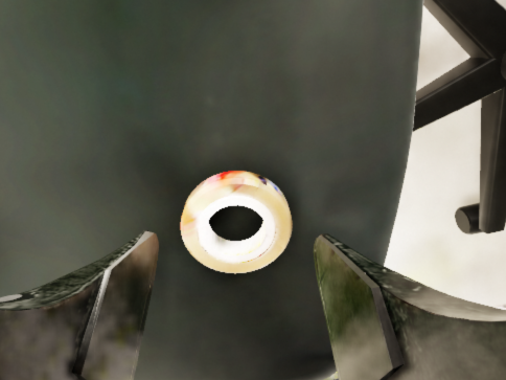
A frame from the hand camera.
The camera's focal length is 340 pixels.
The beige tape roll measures 4.9 centimeters across.
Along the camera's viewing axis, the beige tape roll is 14.2 centimeters out.
